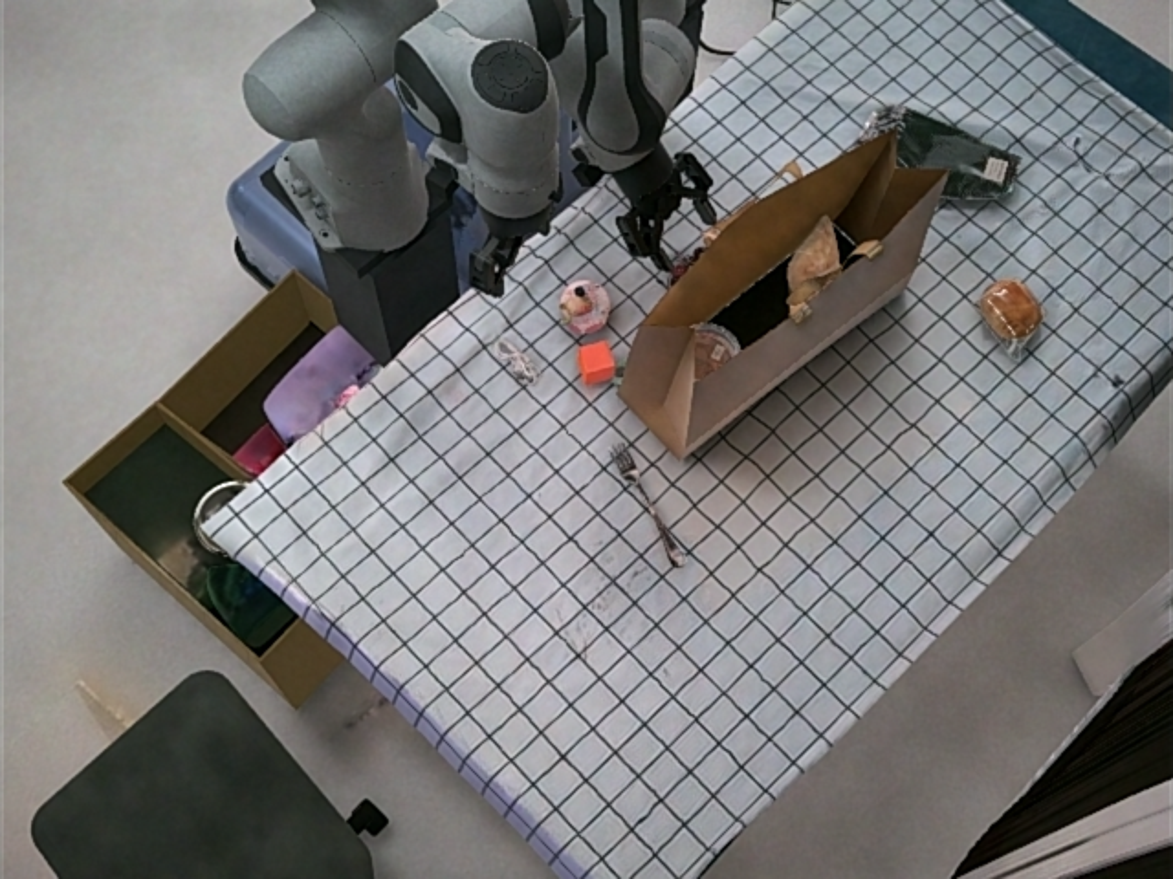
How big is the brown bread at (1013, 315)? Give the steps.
Actual size ≈ 8.5 cm
Edge pixels: (991, 285), (1029, 336)
Apparent size = √((1029 − 991)² + (336 − 285)²) = 64 px
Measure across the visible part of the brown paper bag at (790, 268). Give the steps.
Actual size ≈ 46.4 cm
Edge pixels: (620, 399), (923, 168)
Apparent size = √((923 − 620)² + (399 − 168)²) = 381 px
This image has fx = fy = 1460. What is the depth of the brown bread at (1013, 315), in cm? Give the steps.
Distance = focal length × actual size / apparent size = 1460 × 8.5 / 64 = 193.9 cm
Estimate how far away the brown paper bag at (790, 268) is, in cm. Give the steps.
Distance = focal length × actual size / apparent size = 1460 × 46.4 / 381 = 177.8 cm
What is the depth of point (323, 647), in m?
2.312
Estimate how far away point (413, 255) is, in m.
1.993
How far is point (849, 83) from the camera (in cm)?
208.5
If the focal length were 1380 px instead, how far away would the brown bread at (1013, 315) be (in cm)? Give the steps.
Distance = focal length × actual size / apparent size = 1380 × 8.5 / 64 = 183.3 cm
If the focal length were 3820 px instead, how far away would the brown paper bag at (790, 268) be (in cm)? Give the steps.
Distance = focal length × actual size / apparent size = 3820 × 46.4 / 381 = 465.2 cm
